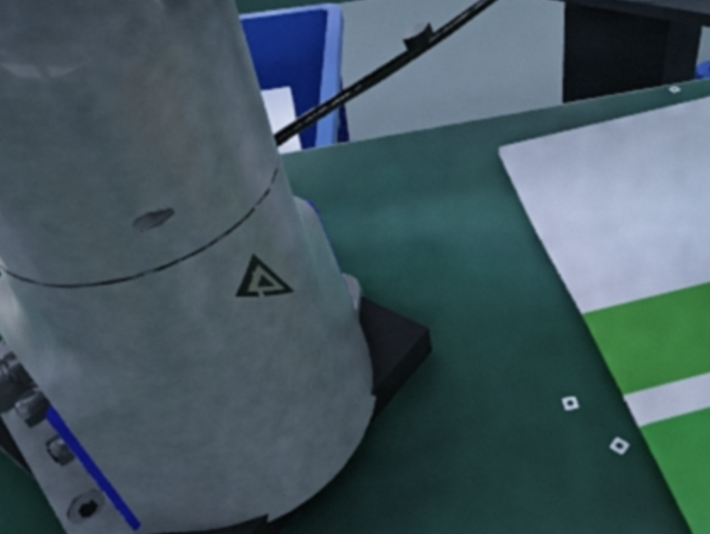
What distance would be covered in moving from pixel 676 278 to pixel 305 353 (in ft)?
0.730

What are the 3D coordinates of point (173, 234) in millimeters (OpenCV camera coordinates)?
(-58, -11, 236)

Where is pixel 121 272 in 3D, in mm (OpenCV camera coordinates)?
(-74, 1, 238)

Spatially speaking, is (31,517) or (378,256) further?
(378,256)

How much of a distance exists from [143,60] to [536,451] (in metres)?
0.247

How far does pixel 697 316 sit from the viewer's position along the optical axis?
0.369 metres

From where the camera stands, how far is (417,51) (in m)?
0.335

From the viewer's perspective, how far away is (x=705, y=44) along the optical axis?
199.5 centimetres

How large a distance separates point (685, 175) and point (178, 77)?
1.189 ft

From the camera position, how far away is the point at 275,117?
3.211 ft

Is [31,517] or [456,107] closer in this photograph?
[31,517]

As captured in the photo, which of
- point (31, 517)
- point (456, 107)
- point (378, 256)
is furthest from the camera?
point (456, 107)

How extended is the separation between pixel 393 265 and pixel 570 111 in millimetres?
208

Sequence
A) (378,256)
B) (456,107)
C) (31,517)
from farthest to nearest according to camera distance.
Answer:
(456,107)
(378,256)
(31,517)

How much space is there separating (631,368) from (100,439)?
0.247 meters

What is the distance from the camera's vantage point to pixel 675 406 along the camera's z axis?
33.3 centimetres

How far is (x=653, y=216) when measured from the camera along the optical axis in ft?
1.410

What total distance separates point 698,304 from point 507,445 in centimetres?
13.5

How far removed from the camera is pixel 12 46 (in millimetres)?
189

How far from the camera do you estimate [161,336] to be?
259 mm

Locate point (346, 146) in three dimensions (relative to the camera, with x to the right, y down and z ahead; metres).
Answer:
(-0.005, -0.094, 0.551)

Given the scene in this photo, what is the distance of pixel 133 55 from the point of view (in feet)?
0.654
